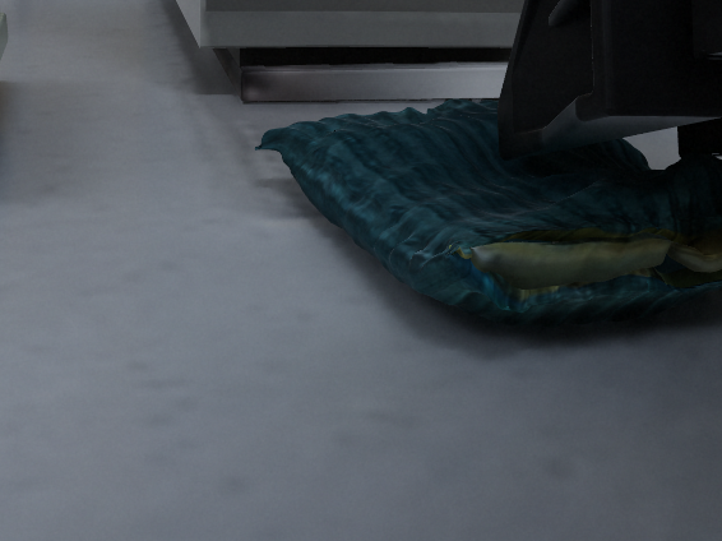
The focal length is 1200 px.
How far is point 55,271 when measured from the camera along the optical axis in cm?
23.6

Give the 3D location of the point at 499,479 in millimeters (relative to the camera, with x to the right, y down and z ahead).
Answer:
(20, 30, 178)

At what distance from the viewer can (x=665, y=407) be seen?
0.657ft

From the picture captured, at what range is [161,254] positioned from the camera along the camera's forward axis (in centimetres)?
24.6

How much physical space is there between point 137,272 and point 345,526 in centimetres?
9.0

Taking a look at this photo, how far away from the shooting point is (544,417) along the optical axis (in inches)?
7.67

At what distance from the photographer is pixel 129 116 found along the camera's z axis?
13.11 inches

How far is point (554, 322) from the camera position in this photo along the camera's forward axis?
222 millimetres

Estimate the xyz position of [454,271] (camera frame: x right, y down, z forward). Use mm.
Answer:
(15, 0, 198)

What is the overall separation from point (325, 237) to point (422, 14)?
11.9 cm

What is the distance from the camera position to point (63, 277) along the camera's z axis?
0.765ft

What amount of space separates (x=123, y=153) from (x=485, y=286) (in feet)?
0.450

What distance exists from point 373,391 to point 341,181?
0.064m

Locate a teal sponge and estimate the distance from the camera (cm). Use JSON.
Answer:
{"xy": [605, 236], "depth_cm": 20.6}

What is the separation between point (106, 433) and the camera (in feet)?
0.600
